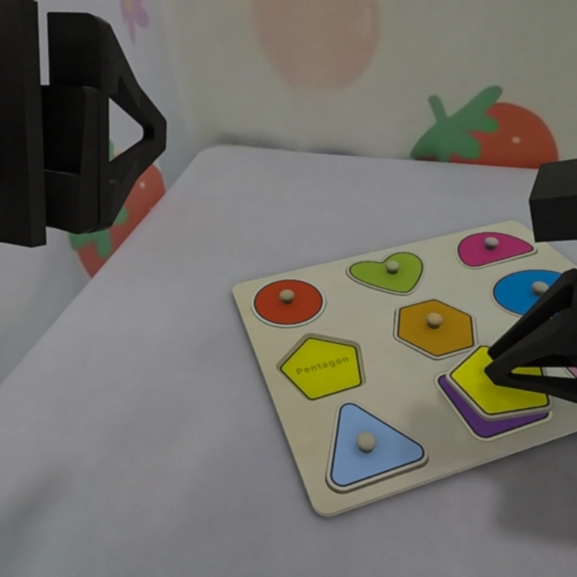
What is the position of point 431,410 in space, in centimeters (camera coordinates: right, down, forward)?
(10.0, 8.5, 35.4)

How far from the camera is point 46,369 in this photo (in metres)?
0.407

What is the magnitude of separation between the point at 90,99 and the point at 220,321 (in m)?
0.300

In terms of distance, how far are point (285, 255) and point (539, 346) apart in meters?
0.276

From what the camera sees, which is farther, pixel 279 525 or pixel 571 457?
pixel 571 457

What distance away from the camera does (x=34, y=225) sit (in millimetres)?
145

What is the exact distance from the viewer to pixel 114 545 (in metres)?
0.297

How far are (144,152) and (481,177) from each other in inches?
20.16

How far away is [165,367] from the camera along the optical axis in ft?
1.322

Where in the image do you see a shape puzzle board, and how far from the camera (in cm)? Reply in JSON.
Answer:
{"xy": [352, 370], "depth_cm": 38.9}

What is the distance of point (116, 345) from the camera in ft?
1.392

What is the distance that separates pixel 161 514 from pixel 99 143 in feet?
0.780

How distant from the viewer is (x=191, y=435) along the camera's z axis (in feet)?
1.159

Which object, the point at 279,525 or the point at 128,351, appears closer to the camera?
the point at 279,525

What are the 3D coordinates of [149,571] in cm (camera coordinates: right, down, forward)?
(-7.9, 15.9, 28.5)

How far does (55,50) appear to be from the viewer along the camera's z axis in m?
0.160

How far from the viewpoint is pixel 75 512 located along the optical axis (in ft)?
1.030

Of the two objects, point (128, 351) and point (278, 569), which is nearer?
point (278, 569)
